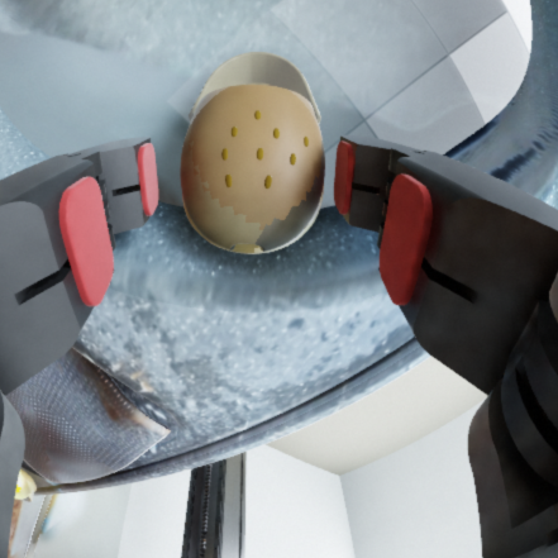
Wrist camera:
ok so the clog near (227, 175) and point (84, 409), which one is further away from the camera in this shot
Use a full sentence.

Seen from the camera, of the clog near (227, 175) and point (84, 409) the further one is point (84, 409).

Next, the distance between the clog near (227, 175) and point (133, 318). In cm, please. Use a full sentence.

In the real scene, the clog near (227, 175) and point (133, 318) are separated by 9.4 cm, point to point.

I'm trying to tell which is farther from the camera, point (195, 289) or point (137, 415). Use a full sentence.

Between point (195, 289) and point (137, 415), the greater distance from the camera belongs to point (137, 415).

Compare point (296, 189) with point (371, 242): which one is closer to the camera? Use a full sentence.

Of point (371, 242) and point (296, 189), the one nearer the lens is point (296, 189).

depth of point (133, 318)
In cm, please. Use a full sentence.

From where the picture was taken, point (133, 318) is about 15.6 cm away.

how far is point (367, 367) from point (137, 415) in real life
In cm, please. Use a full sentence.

The 3D distance between point (137, 415) and point (367, 367) comes to 18.1 cm.

